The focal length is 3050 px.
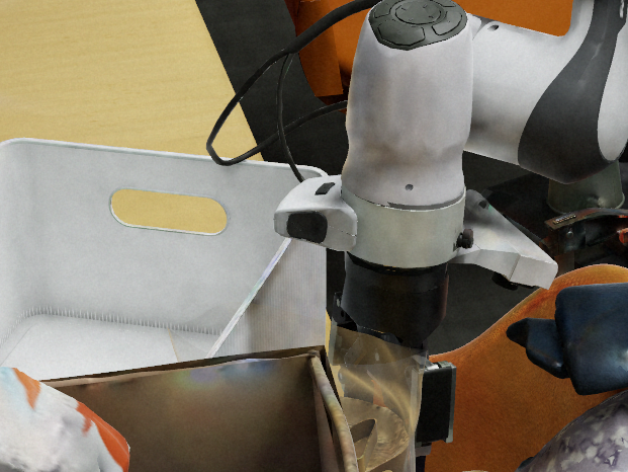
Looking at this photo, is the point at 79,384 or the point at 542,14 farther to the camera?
the point at 542,14

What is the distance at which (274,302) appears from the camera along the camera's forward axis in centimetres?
228.5

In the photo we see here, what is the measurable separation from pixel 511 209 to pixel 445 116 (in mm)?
548

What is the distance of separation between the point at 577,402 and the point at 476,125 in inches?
14.66

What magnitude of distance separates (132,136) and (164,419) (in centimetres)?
89.8

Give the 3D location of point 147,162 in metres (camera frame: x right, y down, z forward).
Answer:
(-0.133, -0.059, 2.440)

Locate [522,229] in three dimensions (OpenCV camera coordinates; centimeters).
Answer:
(17.8, -0.6, 261.5)

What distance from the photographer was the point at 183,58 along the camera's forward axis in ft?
9.738

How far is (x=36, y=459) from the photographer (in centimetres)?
182.5

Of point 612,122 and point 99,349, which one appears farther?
point 99,349

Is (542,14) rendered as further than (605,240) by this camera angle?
Yes

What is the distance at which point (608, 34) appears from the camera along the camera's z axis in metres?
2.138

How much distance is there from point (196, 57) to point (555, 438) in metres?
0.834

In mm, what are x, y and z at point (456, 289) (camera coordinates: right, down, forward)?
(190, 71, 4073)

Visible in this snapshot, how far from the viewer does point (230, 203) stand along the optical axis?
2.430m

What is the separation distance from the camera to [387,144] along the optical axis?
2.106 m

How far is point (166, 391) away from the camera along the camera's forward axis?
1.944 meters

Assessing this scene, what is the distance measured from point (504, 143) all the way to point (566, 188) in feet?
1.519

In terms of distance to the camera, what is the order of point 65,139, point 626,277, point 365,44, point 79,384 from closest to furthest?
point 79,384 → point 365,44 → point 626,277 → point 65,139

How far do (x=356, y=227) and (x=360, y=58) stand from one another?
122 mm

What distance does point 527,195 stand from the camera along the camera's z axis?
8.732 feet

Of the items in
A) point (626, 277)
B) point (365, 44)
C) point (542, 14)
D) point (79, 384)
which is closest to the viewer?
point (79, 384)

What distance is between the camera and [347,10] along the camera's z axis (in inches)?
88.34
